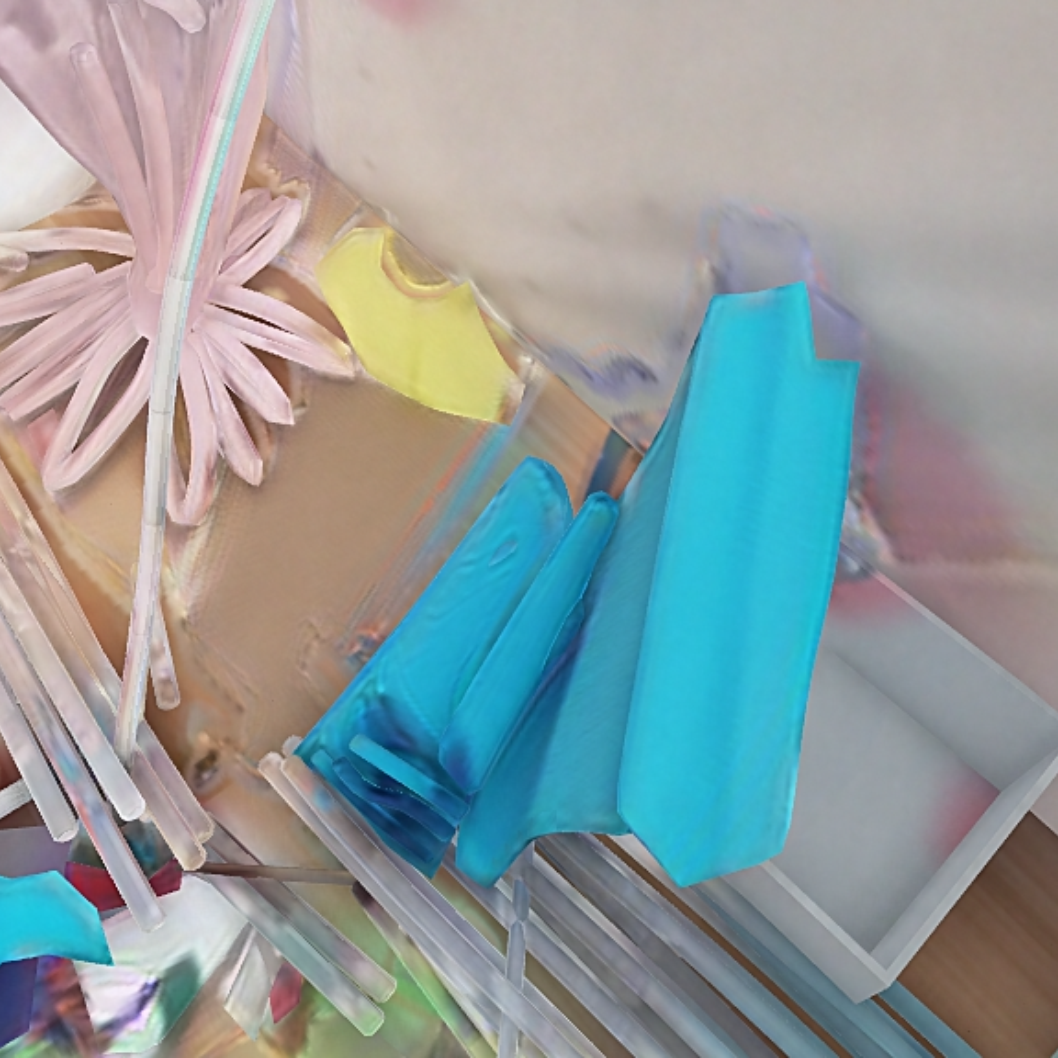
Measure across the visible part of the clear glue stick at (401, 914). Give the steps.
Real size ≈ 8.6 cm
Edge pixels: (264, 756), (477, 1002)
Apparent size = √((477 − 264)² + (1002 − 756)²) = 325 px
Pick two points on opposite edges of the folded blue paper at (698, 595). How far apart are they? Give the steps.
Real size ≈ 15.5 cm
Edge pixels: (474, 881), (855, 396)
Apparent size = √((855 − 474)² + (881 − 396)²) = 617 px
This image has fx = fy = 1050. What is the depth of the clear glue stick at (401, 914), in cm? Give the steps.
Distance from the camera = focal length × real size / apparent size = 1050 × 8.6 / 325 = 27.8 cm
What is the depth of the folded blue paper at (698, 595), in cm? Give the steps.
Distance from the camera = focal length × real size / apparent size = 1050 × 15.5 / 617 = 26.4 cm
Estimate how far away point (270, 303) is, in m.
0.399
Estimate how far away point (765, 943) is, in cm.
27.4
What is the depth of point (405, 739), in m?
0.286
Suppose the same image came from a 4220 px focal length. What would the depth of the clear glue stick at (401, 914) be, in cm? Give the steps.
Distance from the camera = focal length × real size / apparent size = 4220 × 8.6 / 325 = 111.7 cm
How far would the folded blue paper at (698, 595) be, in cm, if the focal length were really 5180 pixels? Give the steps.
Distance from the camera = focal length × real size / apparent size = 5180 × 15.5 / 617 = 130.1 cm
